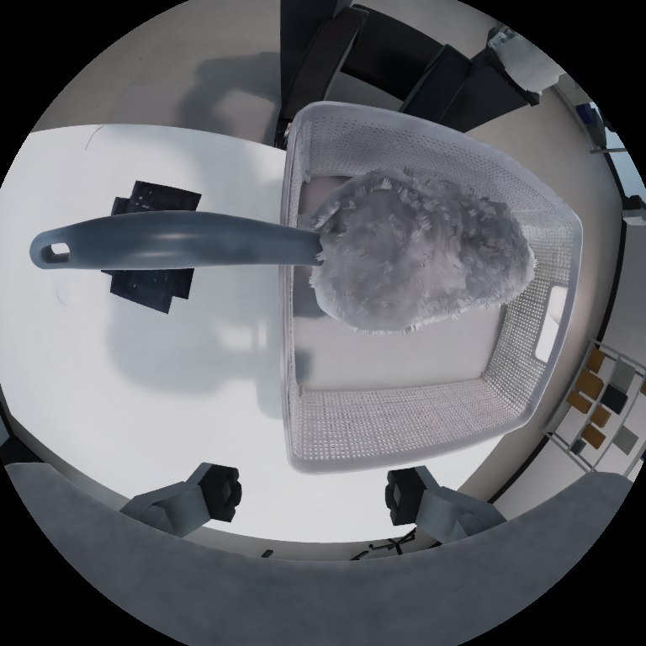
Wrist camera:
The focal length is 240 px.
[request] How much distance separates the camera from the grey duster at x=359, y=251, in centimeters? Answer in JSON.
[reply] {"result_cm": 10.0}
[request] How far does point x=216, y=261 sit from the grey duster at x=359, y=251, in centimeters? Answer in JSON.
[reply] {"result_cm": 6.2}
[request] What's the depth to point x=399, y=190, in centimeters? Answer in JSON.
[reply] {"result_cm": 9.8}
[request] What's the camera depth reading for point x=118, y=435, in centimeters? Answer in JSON.
[reply] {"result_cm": 29.0}
[request] In this picture, how far from the camera is point x=395, y=436, in centimeters? Answer in JSON.
[reply] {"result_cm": 23.3}
[request] Looking at this photo, is point x=256, y=303 or point x=216, y=261 farther from where the picture was taken? Answer in JSON.
[reply] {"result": "point x=256, y=303"}
[request] What's the length of the vector from point x=256, y=303 to point x=399, y=190, in centimeters? Answer in JSON.
[reply] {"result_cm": 19.9}
